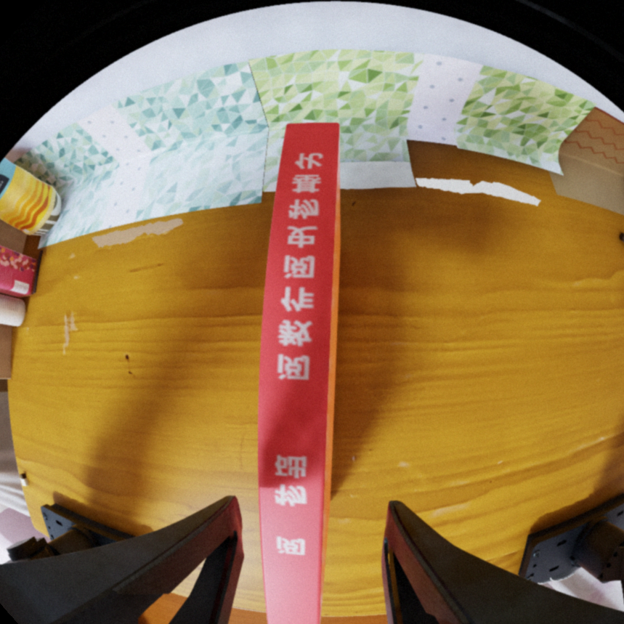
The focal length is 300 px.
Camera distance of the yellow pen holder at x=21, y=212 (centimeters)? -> about 25.9 cm
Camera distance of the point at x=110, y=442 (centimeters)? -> about 26.5 cm
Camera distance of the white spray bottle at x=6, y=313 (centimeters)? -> about 27.1 cm
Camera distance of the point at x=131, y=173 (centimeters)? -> about 31.7 cm
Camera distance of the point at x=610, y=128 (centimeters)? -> about 18.6 cm
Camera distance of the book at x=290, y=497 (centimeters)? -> about 9.5 cm
